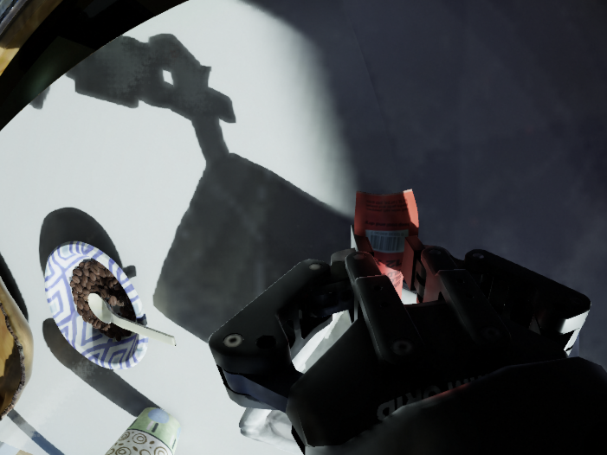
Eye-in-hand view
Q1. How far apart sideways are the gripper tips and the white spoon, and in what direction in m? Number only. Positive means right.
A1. -0.277

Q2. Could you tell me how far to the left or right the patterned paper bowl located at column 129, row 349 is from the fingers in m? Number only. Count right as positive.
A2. -0.237

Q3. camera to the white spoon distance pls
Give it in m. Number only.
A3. 0.285

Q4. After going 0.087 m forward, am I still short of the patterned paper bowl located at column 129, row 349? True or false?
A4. False

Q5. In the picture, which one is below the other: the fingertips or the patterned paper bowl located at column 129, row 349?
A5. The patterned paper bowl located at column 129, row 349

